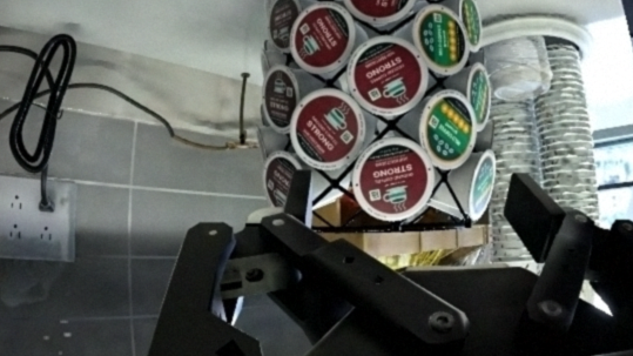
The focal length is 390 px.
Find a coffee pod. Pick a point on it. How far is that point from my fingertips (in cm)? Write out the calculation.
Where the fingertips would meet: pixel (408, 178), depth ≈ 16.9 cm
Coffee pod: pixel (398, 163), depth ≈ 22.5 cm
Forward = object depth - fingertip depth = 22.5 - 16.9 = 5.6 cm
Right of the fingertips ≈ 0.5 cm
Down from the fingertips ≈ -0.8 cm
Distance = √(forward² + right² + down²) = √(5.6² + 0.5² + (-0.8)²) = 5.7 cm
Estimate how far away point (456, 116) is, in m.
0.237
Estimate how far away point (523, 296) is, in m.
0.085
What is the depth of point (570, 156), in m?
0.451
